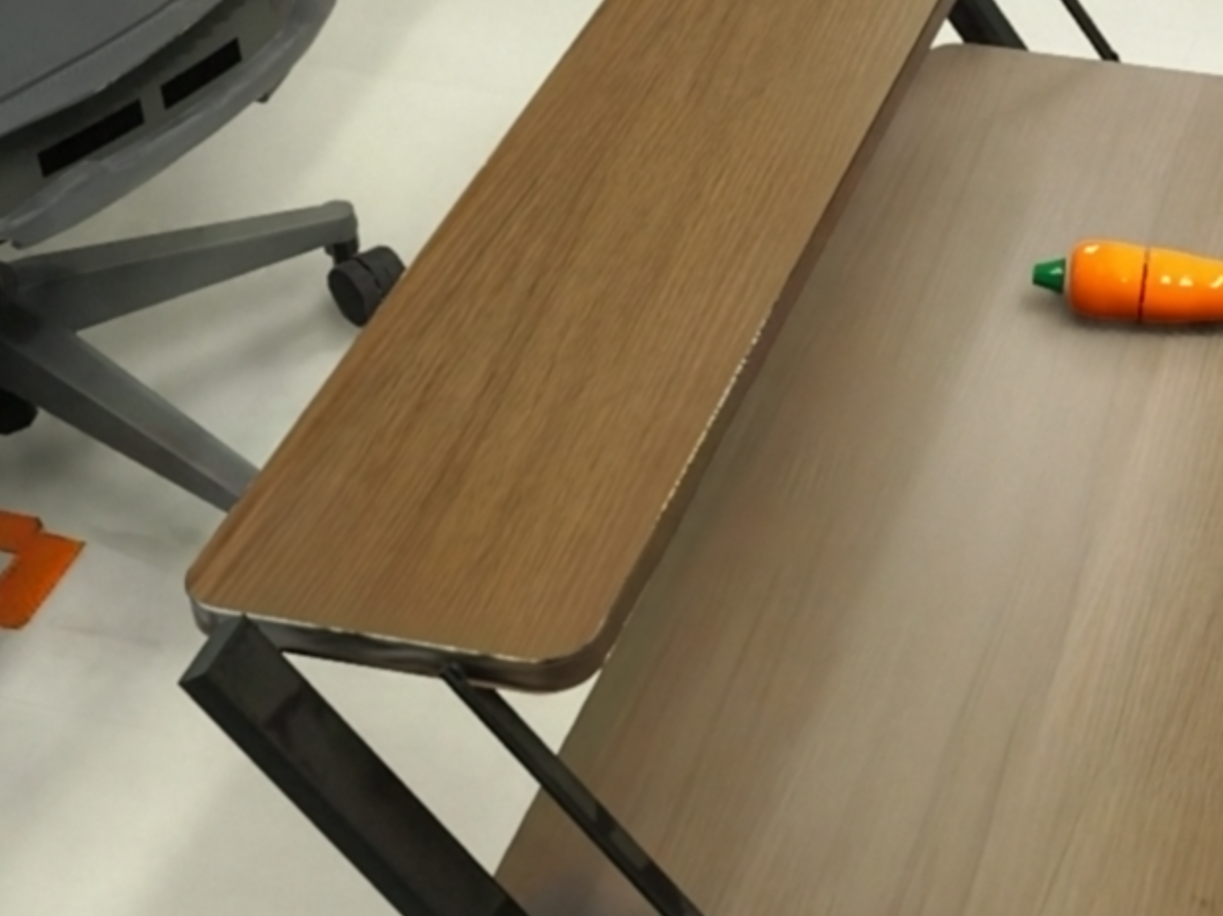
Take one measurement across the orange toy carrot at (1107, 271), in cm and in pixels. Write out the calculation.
True size ≈ 3.4 cm
Edges: (1104, 318), (1109, 242)
Size in pixels = √((1109 − 1104)² + (318 − 242)²) = 76 px
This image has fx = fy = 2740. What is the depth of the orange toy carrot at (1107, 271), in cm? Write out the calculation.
Depth = focal length × true size / size in pixels = 2740 × 3.4 / 76 = 122.6 cm
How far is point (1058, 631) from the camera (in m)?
1.09
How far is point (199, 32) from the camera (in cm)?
198.3
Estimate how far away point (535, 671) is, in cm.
89.3
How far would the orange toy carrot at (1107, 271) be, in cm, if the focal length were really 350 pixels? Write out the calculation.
Depth = focal length × true size / size in pixels = 350 × 3.4 / 76 = 15.7 cm
